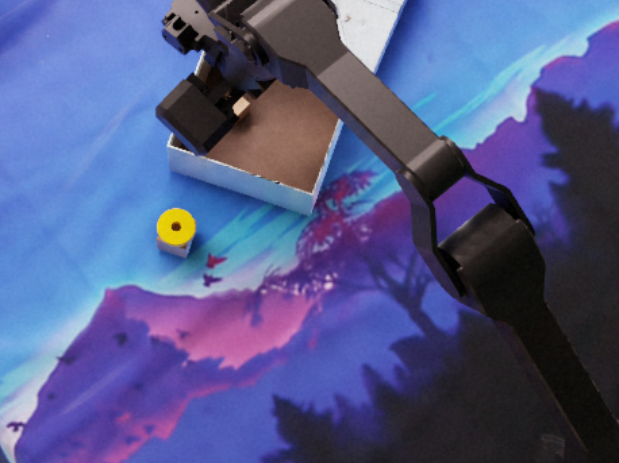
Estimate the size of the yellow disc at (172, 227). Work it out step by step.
Physical size ≈ 3.7 cm
Endpoints: (156, 227), (195, 227)
Size in pixels = 195 - 156 = 39 px
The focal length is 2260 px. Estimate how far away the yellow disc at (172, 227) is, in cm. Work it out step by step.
Depth = focal length * physical size / size in pixels = 2260 * 3.7 / 39 = 214.4 cm
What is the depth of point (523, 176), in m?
2.197
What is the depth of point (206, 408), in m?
2.119
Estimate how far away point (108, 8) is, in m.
2.225
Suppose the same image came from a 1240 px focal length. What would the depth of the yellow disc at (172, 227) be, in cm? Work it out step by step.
Depth = focal length * physical size / size in pixels = 1240 * 3.7 / 39 = 117.6 cm
